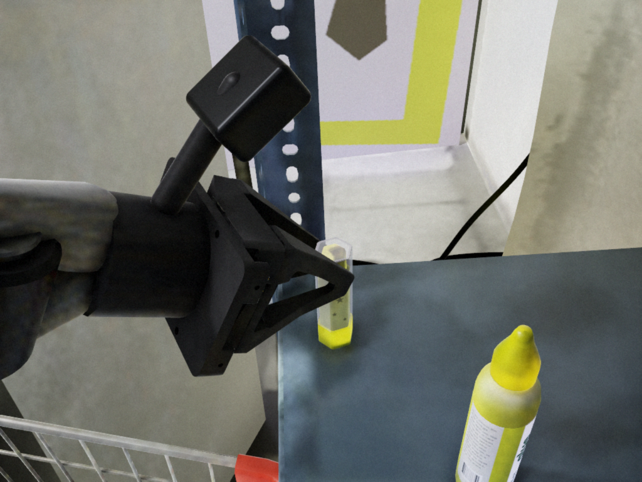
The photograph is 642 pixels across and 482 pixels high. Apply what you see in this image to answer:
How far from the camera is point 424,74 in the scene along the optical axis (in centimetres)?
200.8

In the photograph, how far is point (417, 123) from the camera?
6.969 ft

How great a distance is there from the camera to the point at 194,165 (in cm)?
26.8

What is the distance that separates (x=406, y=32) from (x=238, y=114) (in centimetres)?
178.7

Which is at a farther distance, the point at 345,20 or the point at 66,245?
the point at 345,20

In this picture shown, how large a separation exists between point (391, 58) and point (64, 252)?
1.84 m

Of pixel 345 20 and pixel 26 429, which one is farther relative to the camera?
pixel 345 20

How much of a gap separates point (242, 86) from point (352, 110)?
1843mm

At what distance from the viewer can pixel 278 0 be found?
1.78m

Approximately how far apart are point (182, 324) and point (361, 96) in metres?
1.81

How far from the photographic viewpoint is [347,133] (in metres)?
2.11

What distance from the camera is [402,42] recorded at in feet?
6.32

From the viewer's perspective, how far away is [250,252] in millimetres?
276

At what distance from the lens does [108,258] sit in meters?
0.26

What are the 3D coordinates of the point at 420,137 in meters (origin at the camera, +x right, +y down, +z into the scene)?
(0.349, -0.364, 2.162)

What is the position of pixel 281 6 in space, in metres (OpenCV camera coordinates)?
(-0.116, -0.683, 1.797)

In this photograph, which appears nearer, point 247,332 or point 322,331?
point 247,332
